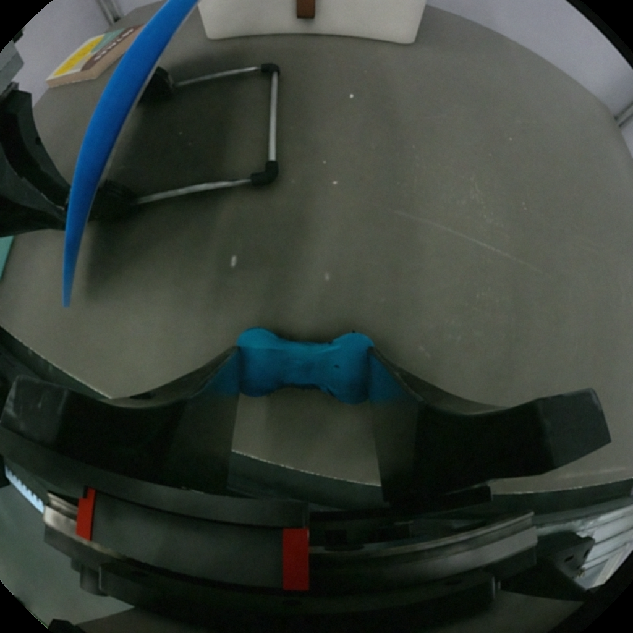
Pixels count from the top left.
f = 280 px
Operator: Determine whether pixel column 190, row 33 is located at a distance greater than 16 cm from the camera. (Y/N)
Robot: Y.
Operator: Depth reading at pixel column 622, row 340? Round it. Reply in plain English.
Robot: About 17 cm from the camera.
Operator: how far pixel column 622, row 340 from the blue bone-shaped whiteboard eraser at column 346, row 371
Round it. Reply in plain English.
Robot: Close to 31 cm.
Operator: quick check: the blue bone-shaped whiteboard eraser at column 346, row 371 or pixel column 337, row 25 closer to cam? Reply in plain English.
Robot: The blue bone-shaped whiteboard eraser at column 346, row 371 is closest.
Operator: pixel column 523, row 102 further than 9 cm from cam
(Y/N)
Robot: Y.
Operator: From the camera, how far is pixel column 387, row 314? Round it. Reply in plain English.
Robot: Approximately 17 cm.
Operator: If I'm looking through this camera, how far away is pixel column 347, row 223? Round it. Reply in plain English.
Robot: Close to 18 cm.
